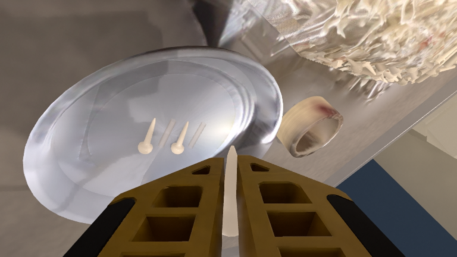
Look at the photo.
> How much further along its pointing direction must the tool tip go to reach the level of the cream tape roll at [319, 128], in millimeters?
About 268 millimeters.
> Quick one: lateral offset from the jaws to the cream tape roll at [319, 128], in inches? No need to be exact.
Right 6 inches.
